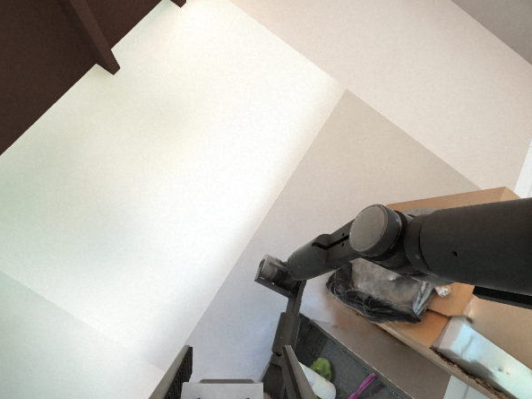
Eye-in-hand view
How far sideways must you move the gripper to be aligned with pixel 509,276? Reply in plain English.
Centering the tool tip on pixel 509,276 calls for a sideways translation of 0.270 metres to the right.
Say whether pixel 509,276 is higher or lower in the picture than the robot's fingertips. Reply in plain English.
In the picture, pixel 509,276 appears higher than the robot's fingertips.
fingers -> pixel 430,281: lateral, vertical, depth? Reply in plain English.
In the tool frame, pixel 430,281 is offset from the fingertips by 0.325 metres to the right, 0.017 metres up and 0.182 metres forward.
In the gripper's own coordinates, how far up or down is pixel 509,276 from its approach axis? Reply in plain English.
Measured in the wrist cam image, pixel 509,276's vertical distance from the end effector's aim line is 0.059 metres up.
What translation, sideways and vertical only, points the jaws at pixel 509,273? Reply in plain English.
Aiming the tool tip at pixel 509,273 without moving forward requires 0.268 metres to the right and 0.063 metres up.
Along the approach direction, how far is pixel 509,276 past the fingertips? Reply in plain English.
Counting only the direction the gripper points, pixel 509,276 is ahead of the jaw tips by 0.020 metres.
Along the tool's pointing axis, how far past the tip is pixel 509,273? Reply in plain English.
The forward offset of pixel 509,273 from the gripper's fingertips along the approach axis is 0.018 metres.
